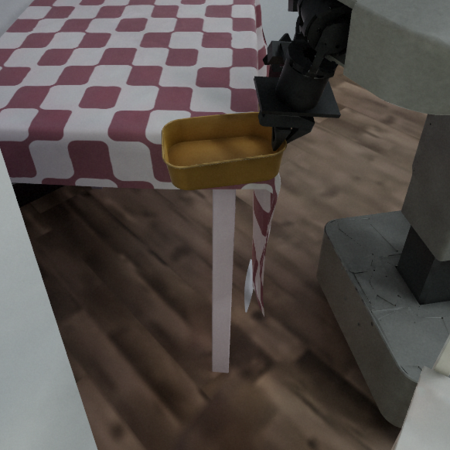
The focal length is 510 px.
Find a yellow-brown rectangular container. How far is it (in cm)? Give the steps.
Location: (194, 144)
Endpoints: (162, 157), (286, 142)
Span in the image = √((286 - 162)² + (157 - 142)²) = 125 px
Physical span ≈ 17.2 cm
Distance = focal length × physical span / span in the image = 510 × 17.2 / 125 = 70.2 cm
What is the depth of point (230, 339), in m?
1.424
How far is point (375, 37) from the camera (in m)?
0.491
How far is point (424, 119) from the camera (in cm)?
221.4
